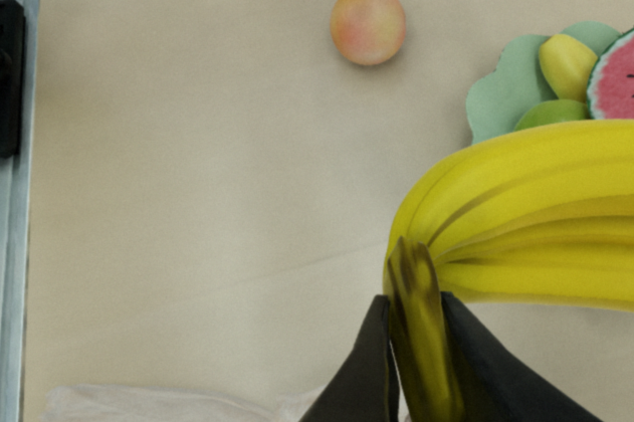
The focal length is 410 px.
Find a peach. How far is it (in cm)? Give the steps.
Location: (383, 31)
Endpoints: (329, 24), (405, 24)
Size in the image = 405 − 329 = 76 px
Real size ≈ 7.4 cm
Distance from the camera = focal length × real size ÷ size in the image = 410 × 7.4 ÷ 76 = 39.9 cm
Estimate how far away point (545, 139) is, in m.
0.145
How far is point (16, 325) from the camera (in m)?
0.345
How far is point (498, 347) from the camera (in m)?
0.087
